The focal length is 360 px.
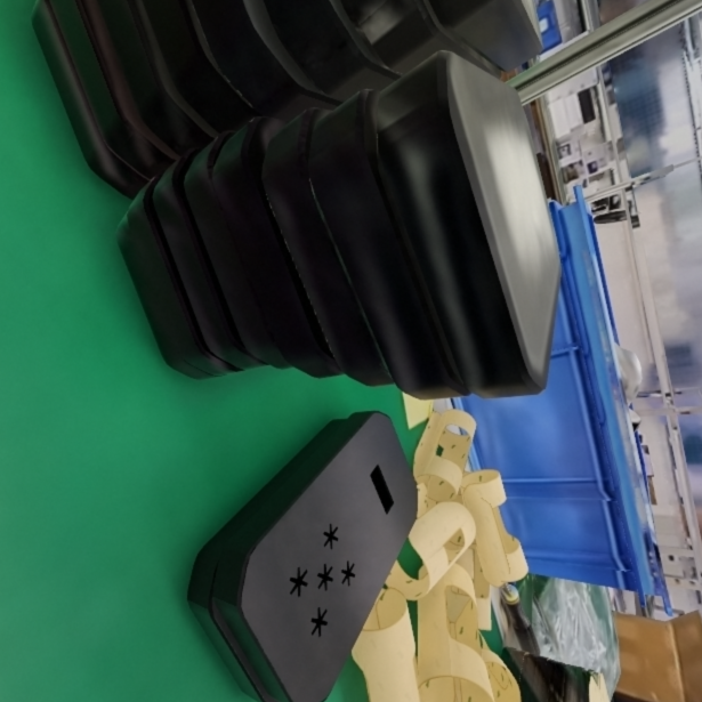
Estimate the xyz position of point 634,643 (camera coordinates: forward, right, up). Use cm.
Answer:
(102.1, 80.5, -83.1)

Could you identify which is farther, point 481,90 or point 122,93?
point 122,93

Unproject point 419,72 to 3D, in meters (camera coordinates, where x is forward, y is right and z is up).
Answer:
(0.080, 0.015, 0.061)

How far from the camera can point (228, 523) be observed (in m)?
0.19

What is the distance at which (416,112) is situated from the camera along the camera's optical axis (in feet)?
0.25

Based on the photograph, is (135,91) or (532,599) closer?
(135,91)

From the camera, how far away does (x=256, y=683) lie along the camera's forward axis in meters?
0.17

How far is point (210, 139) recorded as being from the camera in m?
0.14

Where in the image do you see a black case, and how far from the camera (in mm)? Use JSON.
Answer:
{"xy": [308, 555], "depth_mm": 180}

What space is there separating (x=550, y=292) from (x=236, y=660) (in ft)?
0.68

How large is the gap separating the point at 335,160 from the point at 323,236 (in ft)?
0.07

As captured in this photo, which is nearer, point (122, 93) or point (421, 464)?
point (122, 93)

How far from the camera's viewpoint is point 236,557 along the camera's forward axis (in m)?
0.16

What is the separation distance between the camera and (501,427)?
0.43 m

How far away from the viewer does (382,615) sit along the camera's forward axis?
0.26 meters

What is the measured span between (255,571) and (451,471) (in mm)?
218

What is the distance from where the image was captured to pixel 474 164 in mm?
82

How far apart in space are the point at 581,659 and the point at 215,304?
28.85 inches
